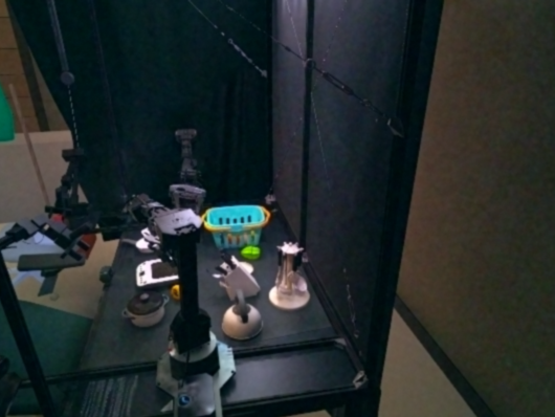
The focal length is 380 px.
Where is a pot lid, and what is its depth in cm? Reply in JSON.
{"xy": [143, 305], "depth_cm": 118.3}
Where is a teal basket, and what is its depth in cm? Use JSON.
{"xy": [260, 212], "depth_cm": 164.6}
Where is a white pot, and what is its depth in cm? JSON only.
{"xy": [147, 319], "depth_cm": 117.3}
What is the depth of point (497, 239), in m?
1.498
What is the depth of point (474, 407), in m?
1.712
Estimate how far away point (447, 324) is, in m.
1.869
